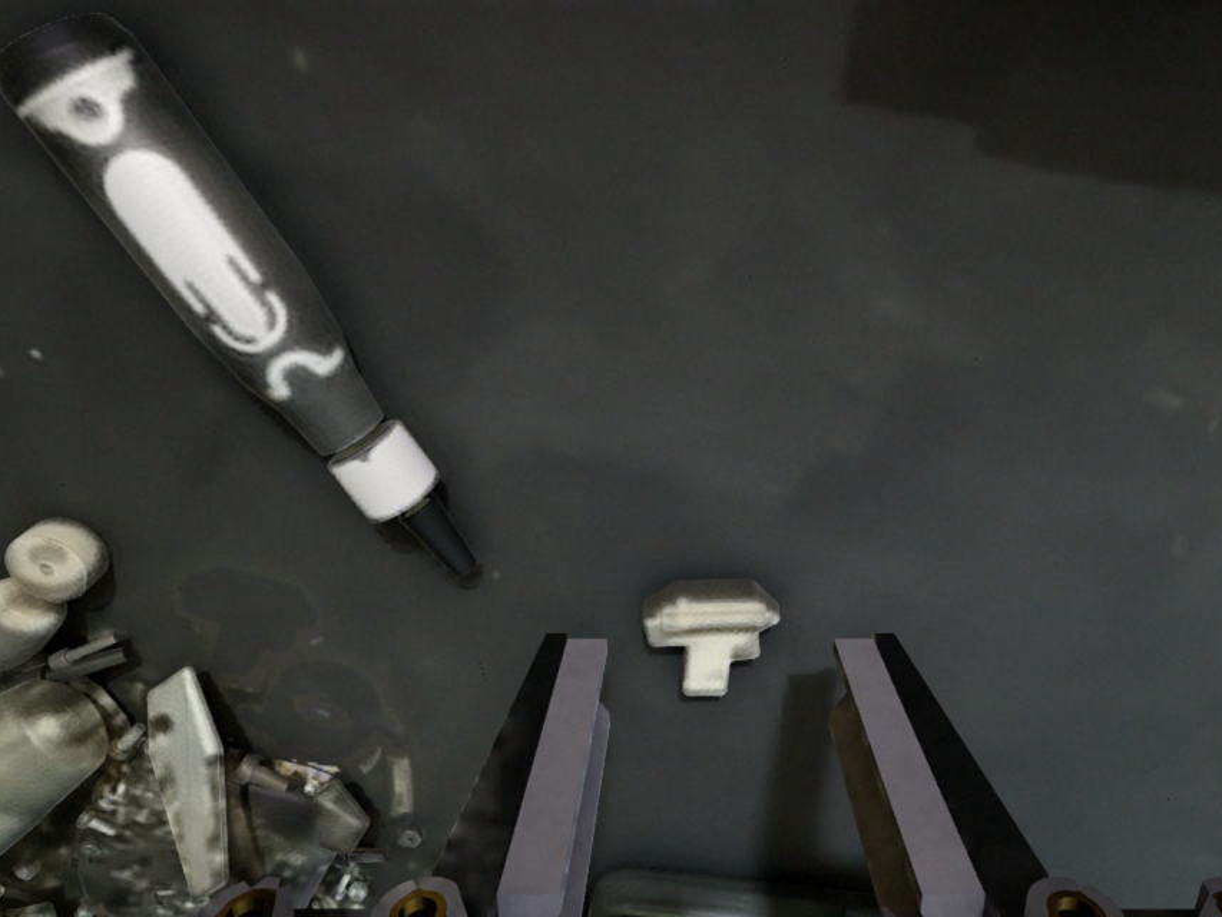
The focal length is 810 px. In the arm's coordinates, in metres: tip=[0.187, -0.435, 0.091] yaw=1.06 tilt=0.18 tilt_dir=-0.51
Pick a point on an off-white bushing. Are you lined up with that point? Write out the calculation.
Off-white bushing: at (2, 608)
Spot straight below the gripper: (715, 603)
Error right in the picture ≈ -0.154 m
Error up in the picture ≈ 0.003 m
Picture right, in the arm's axes = (cos(yaw), sin(yaw)) = (cos(1.06), sin(1.06)) = (0.489, 0.872)
Picture up, in the arm's axes = (-sin(yaw), cos(yaw)) = (-0.872, 0.489)
Move = error right * picture right + error up * picture up = -0.154 * (0.489, 0.872) + 0.003 * (-0.872, 0.489) = (-0.078, -0.133) m
Target = tip + move = (0.187, -0.435) + (-0.078, -0.133) = (0.109, -0.568) m
Length of the move = sqrt((-0.078)^2 + (-0.133)^2) = 0.154 m
Lined up (within 0.02 m)? 0.154 >= 0.02, so no
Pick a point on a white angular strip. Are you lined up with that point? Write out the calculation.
White angular strip: at (194, 810)
Spot straight below the gripper: (715, 603)
Error right in the picture ≈ -0.120 m
Error up in the picture ≈ -0.046 m
Picture right, in the arm's axes = (cos(yaw), sin(yaw)) = (cos(1.06), sin(1.06)) = (0.489, 0.872)
Picture up, in the arm's axes = (-sin(yaw), cos(yaw)) = (-0.872, 0.489)
Move = error right * picture right + error up * picture up = -0.120 * (0.489, 0.872) + (-0.046) * (-0.872, 0.489) = (-0.019, -0.127) m
Target = tip + move = (0.187, -0.435) + (-0.019, -0.127) = (0.168, -0.562) m
Length of the move = sqrt((-0.019)^2 + (-0.127)^2) = 0.128 m
Lined up (within 0.02 m)? 0.128 >= 0.02, so no
